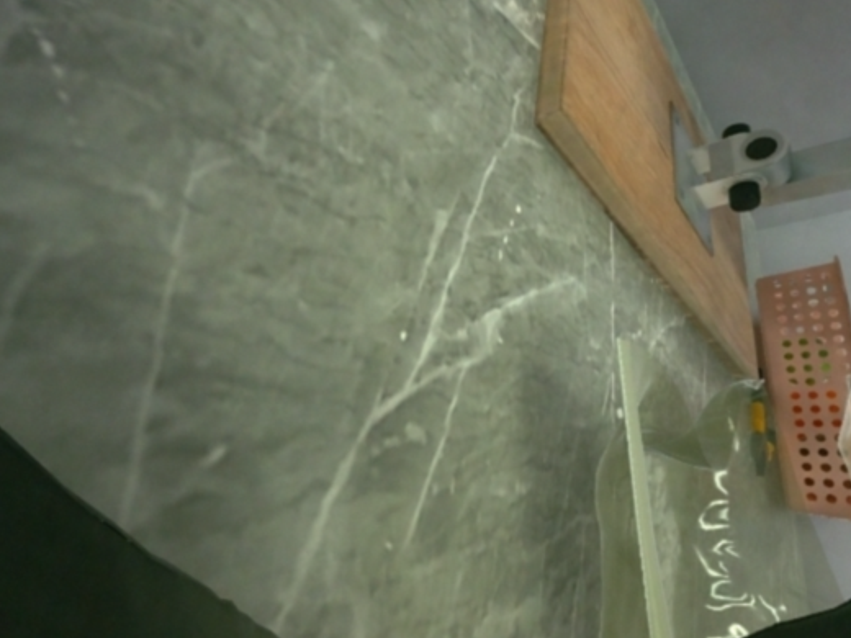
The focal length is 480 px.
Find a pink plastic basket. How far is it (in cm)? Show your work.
Pixel: (781, 395)
Edge pixels: (800, 268), (836, 518)
Size in the image = √((836 - 800)² + (518 - 268)²) = 253 px
Real size ≈ 26.8 cm
Depth = focal length × real size / size in the image = 480 × 26.8 / 253 = 50.8 cm
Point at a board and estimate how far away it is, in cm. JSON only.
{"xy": [624, 64], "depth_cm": 31.6}
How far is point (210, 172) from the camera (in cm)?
10.8
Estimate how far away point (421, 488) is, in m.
0.14
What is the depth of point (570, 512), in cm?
20.2
